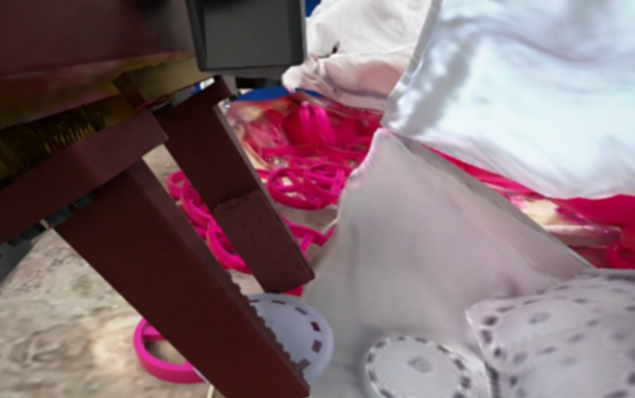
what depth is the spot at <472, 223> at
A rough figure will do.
Approx. 8 inches.
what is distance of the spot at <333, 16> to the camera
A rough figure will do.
Approx. 18 inches.
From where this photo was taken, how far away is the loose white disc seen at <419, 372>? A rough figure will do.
Approx. 6 inches.
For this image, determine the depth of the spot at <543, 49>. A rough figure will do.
Approx. 6 inches.
